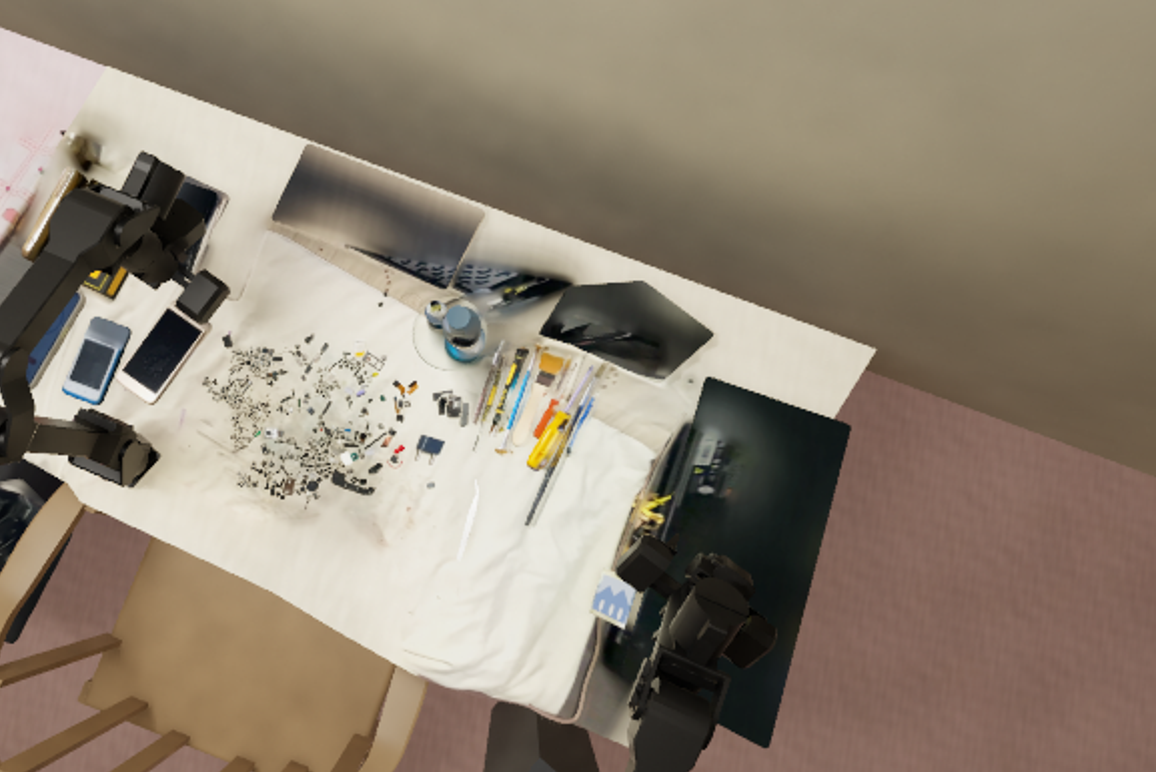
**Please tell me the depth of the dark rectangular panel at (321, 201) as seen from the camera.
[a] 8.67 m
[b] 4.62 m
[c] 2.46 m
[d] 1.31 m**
d

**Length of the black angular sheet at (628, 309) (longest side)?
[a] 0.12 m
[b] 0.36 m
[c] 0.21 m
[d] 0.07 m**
c

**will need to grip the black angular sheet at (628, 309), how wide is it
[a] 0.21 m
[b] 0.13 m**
b

